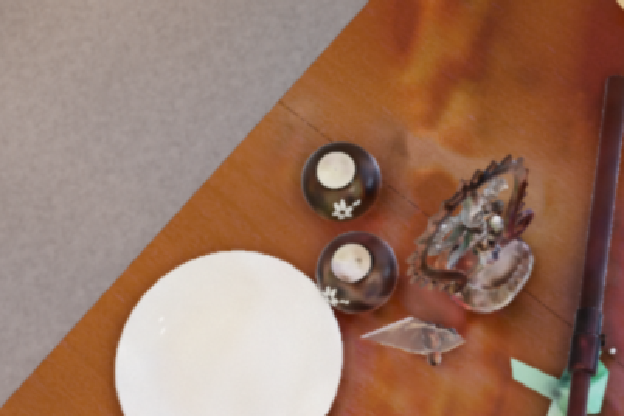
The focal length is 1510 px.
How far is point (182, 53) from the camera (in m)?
2.41
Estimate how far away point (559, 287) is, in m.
1.42
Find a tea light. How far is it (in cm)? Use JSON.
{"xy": [356, 269], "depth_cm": 139.3}
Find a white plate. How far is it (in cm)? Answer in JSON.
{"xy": [211, 334], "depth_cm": 144.8}
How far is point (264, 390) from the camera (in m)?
1.43
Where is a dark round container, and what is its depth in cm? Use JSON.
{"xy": [345, 297], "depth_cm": 139.6}
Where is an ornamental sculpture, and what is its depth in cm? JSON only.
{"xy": [469, 278], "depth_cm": 139.1}
